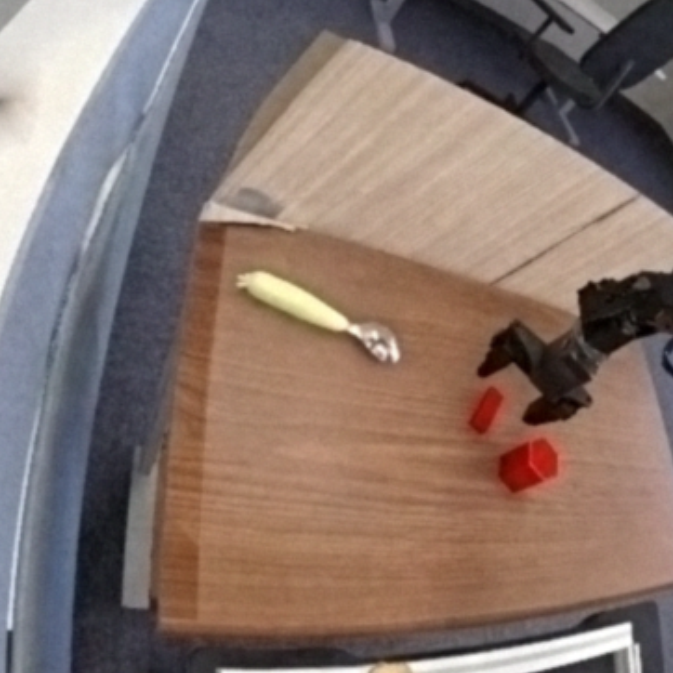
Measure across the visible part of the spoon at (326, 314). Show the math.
Actual span ≈ 14.4 cm
Endpoints: (245, 273), (399, 351)
Span in the image = √((399 − 245)² + (351 − 273)²) = 173 px
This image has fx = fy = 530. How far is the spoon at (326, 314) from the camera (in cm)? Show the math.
Depth = focal length × actual span / span in the image = 530 × 14.4 / 173 = 44.1 cm
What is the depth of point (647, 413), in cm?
59.6
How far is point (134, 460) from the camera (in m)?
0.964
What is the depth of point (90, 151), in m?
0.332
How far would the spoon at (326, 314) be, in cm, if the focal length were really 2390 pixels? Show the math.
Depth = focal length × actual span / span in the image = 2390 × 14.4 / 173 = 198.9 cm
